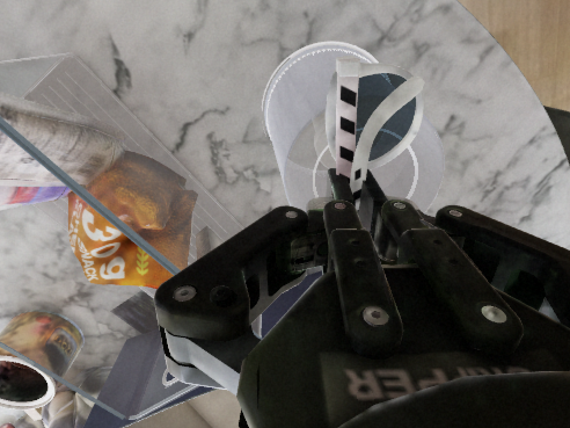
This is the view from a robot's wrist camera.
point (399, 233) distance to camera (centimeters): 11.1
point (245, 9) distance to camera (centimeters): 26.0
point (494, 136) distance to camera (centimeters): 31.3
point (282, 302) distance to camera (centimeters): 36.8
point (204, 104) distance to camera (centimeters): 29.7
